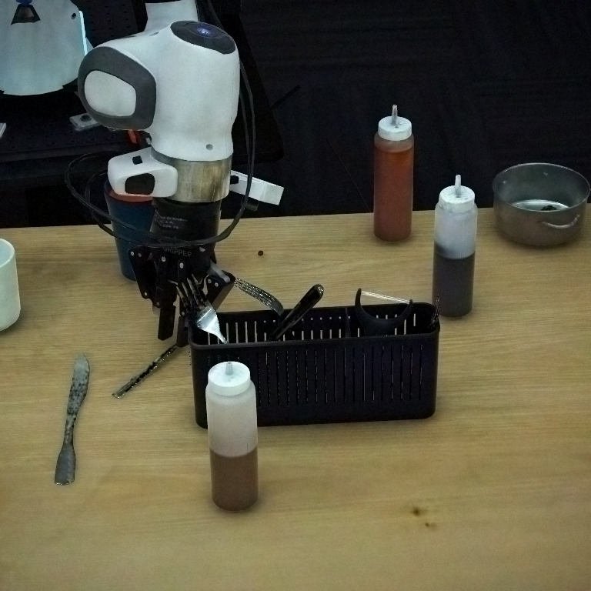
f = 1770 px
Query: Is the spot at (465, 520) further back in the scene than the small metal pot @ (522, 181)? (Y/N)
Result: N
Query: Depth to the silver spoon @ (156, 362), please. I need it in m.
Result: Close to 1.96m.
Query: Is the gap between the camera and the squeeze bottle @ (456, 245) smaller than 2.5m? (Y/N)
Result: Y
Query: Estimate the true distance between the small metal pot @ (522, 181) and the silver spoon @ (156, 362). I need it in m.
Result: Looks like 0.56m.
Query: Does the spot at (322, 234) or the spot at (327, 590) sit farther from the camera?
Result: The spot at (322, 234), by depth.
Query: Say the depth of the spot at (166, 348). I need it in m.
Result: 1.99m.
